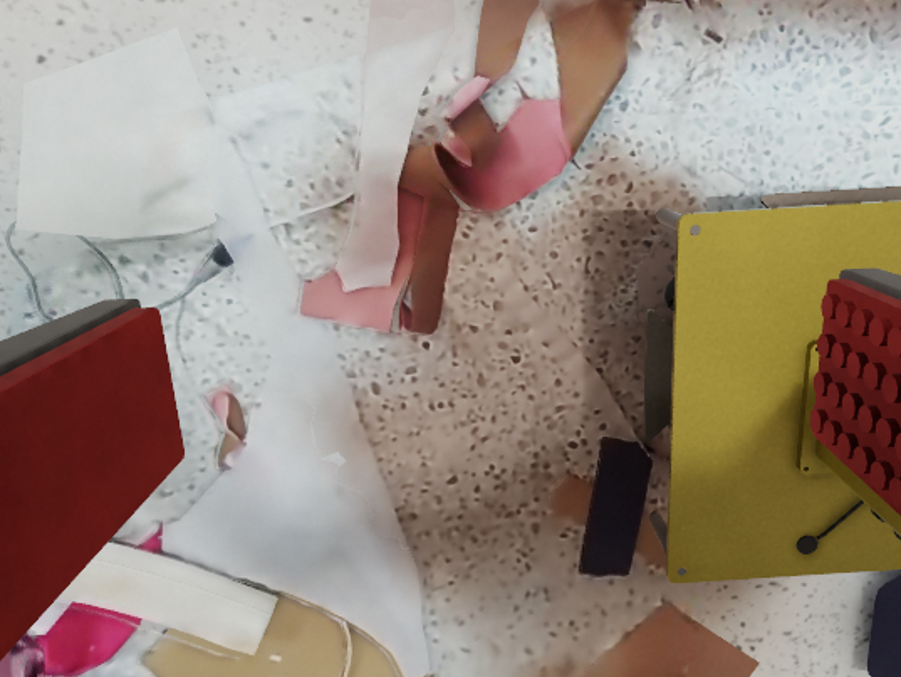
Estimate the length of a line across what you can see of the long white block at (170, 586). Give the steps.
Actual size: about 11.1 cm
Edges: (160, 624), (178, 561)
Size in pixels = sqrt((178 - 160)^2 + (624 - 561)^2) = 66 px
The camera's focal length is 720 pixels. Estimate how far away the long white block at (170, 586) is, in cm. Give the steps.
Depth = focal length * actual size / size in pixels = 720 * 11.1 / 66 = 121.1 cm
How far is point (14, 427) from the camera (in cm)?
6.4
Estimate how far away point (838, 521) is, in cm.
94.9
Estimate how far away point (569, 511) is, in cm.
127.2
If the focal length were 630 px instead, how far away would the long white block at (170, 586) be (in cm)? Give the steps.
Depth = focal length * actual size / size in pixels = 630 * 11.1 / 66 = 106.0 cm
